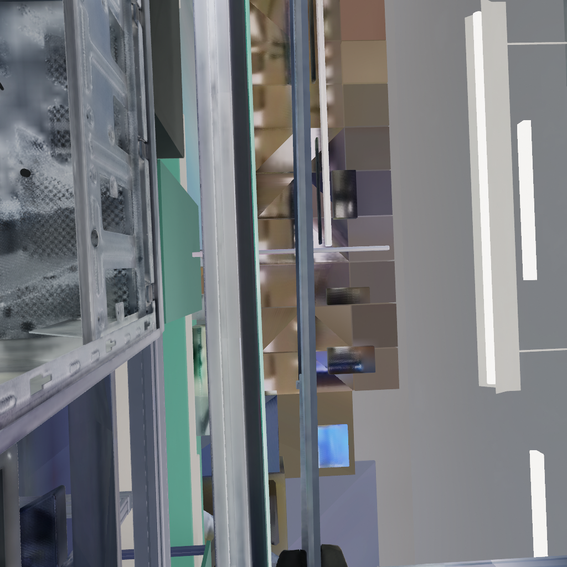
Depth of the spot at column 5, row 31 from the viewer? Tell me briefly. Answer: The spot at column 5, row 31 sits about 41.8 cm away.
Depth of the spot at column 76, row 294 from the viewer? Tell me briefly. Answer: The spot at column 76, row 294 sits about 43.1 cm away.
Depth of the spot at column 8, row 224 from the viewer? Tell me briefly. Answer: The spot at column 8, row 224 sits about 42.6 cm away.
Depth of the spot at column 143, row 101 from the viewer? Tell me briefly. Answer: The spot at column 143, row 101 sits about 41.8 cm away.
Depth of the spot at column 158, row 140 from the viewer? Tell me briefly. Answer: The spot at column 158, row 140 sits about 156.4 cm away.
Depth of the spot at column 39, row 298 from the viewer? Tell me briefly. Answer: The spot at column 39, row 298 sits about 43.0 cm away.
